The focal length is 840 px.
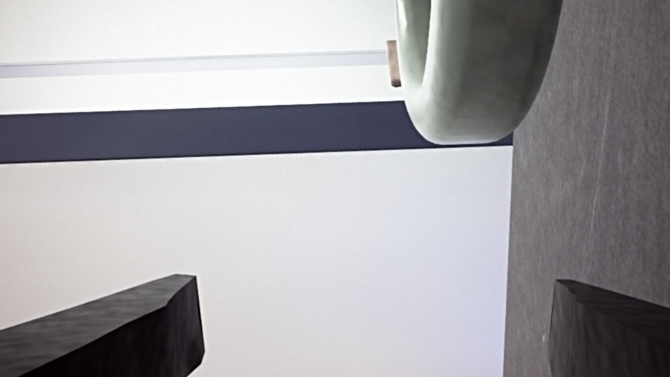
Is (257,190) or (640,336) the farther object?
(257,190)

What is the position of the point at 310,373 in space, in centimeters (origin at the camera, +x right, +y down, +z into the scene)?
(-2.6, 19.4, 88.9)

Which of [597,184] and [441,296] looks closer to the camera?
[597,184]

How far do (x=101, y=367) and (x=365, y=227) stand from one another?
1.127 metres

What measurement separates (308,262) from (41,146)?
2.218 feet

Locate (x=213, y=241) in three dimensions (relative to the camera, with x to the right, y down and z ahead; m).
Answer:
(-0.168, 0.073, 1.174)

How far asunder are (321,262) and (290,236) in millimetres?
89

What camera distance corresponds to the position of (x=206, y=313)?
1007mm

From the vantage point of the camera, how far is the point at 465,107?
65mm

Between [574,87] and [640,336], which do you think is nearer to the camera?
[640,336]

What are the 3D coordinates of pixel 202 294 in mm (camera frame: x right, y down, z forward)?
(-163, 130, 1047)

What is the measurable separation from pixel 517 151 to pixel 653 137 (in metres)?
0.310

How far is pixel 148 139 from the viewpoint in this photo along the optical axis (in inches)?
60.93

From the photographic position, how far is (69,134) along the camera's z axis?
1.590 m

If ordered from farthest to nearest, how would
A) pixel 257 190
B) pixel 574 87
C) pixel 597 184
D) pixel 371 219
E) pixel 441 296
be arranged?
pixel 257 190, pixel 371 219, pixel 441 296, pixel 574 87, pixel 597 184

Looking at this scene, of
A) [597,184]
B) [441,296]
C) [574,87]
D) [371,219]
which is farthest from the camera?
[371,219]

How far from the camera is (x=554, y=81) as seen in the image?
0.532m

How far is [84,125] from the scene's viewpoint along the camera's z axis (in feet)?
5.351

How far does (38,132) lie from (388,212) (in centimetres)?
75.0

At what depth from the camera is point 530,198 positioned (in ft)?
2.045

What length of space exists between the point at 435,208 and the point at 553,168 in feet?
2.277

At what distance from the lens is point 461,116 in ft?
0.220

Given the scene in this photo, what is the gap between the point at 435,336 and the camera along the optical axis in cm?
93.9
